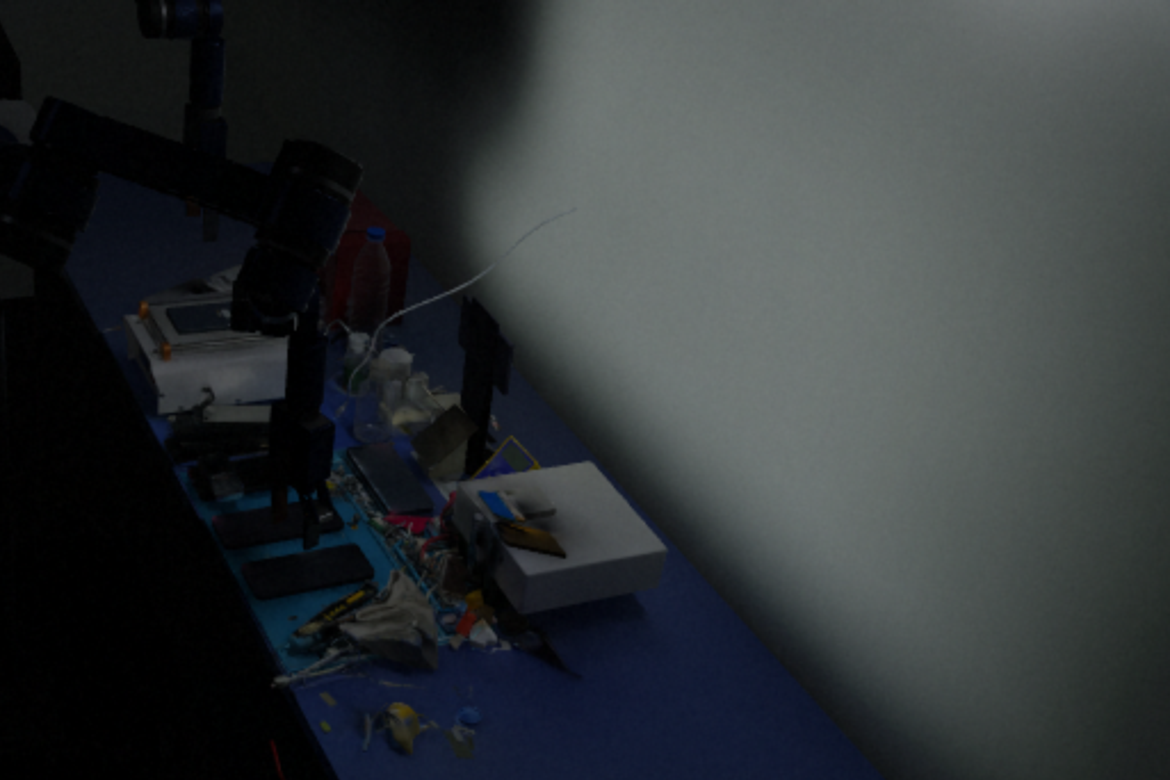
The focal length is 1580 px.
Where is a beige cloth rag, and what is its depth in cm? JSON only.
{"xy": [416, 639], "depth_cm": 193.9}
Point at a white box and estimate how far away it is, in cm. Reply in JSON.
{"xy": [605, 569], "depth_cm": 201.6}
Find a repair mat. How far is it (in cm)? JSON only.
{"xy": [311, 600], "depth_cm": 204.5}
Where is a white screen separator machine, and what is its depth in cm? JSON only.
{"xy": [249, 359], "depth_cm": 236.4}
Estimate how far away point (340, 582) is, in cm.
207.0
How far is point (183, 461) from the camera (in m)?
2.25
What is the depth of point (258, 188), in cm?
153.3
